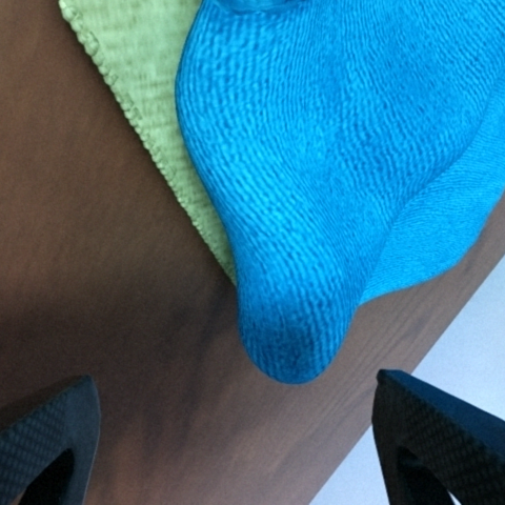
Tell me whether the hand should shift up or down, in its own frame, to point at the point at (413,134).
up
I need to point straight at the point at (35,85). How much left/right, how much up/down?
left: 51 millimetres, up: 65 millimetres
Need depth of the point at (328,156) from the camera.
119 millimetres
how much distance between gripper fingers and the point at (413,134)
90 millimetres
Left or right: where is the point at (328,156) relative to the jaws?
right
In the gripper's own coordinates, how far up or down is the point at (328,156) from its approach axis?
up: 46 millimetres
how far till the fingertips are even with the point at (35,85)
42 millimetres
